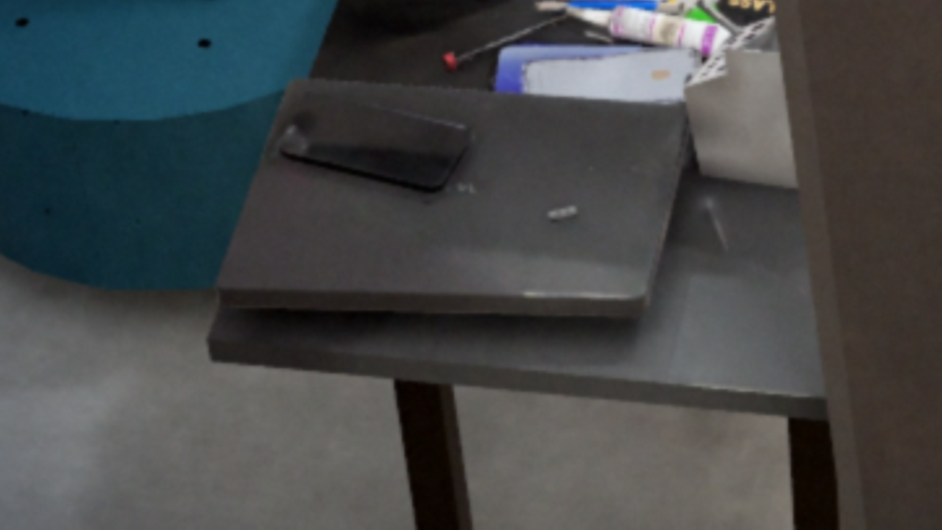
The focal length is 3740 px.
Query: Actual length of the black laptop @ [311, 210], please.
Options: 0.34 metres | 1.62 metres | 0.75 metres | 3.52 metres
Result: 0.34 metres
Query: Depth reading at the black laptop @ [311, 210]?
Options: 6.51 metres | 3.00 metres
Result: 3.00 metres
